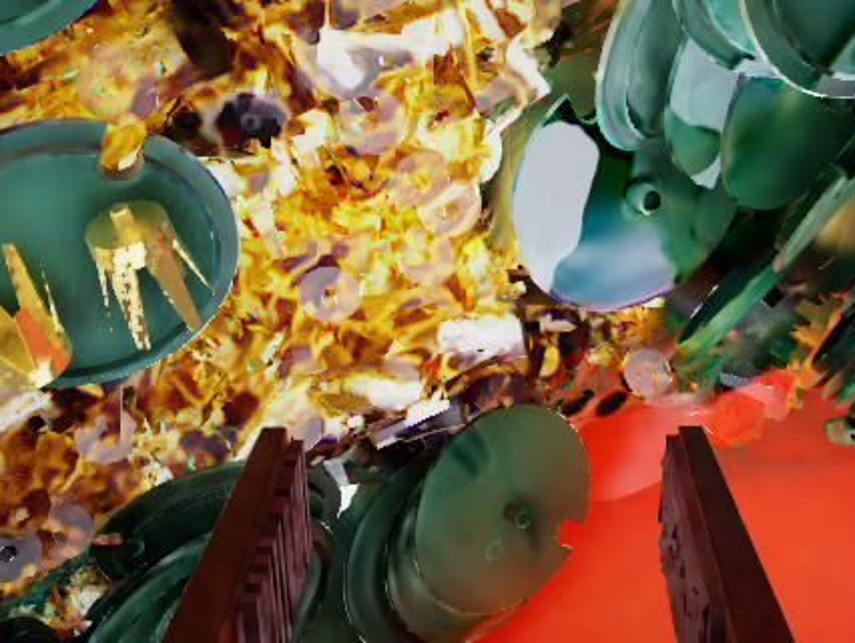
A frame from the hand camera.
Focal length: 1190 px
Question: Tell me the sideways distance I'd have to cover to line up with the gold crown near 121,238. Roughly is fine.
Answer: left 8 centimeters

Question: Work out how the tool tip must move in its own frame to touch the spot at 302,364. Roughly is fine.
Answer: left 5 centimeters, then down 5 centimeters, then forward 15 centimeters

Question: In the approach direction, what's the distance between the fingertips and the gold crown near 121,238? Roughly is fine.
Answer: 8 centimeters

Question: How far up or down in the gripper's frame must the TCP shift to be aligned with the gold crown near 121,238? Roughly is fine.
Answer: up 1 centimeter

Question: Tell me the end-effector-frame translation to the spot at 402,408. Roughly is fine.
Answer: left 3 centimeters, then down 7 centimeters, then forward 16 centimeters

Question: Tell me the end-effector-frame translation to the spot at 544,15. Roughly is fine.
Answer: right 1 centimeter, then up 5 centimeters, then forward 15 centimeters

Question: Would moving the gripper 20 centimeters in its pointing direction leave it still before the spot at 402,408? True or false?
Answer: false

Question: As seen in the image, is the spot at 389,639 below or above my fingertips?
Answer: below

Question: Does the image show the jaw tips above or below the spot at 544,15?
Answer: below

